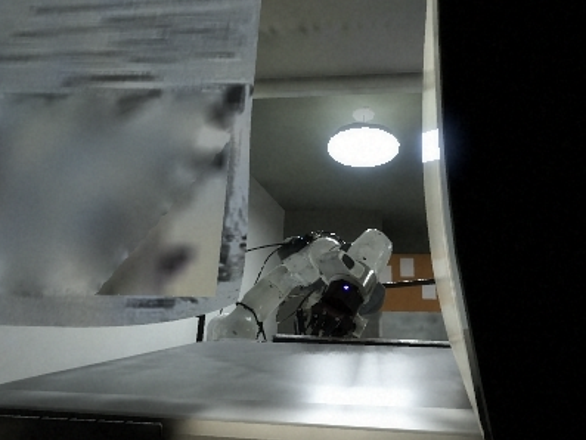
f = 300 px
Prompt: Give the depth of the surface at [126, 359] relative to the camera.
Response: 29.6 cm

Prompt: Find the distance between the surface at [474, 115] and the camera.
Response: 14.5 cm

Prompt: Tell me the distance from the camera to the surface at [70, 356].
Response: 170.7 cm

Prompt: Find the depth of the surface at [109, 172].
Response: 19.6 cm

